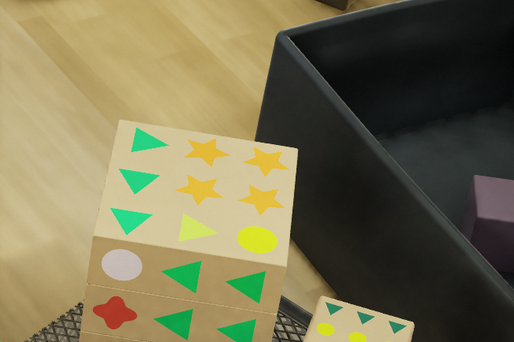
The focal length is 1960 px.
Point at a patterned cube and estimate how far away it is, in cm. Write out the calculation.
Location: (228, 205)
Edge pixels: (93, 229), (287, 255)
Apparent span = √((287 − 93)² + (255 − 229)²) = 196 px
Actual span ≈ 5.5 cm
Distance = focal length × actual span / apparent span = 1960 × 5.5 / 196 = 55.0 cm
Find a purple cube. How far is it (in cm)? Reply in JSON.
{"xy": [505, 243], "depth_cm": 72.5}
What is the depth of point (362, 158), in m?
0.689
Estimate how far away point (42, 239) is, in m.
0.722
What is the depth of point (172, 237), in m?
0.555
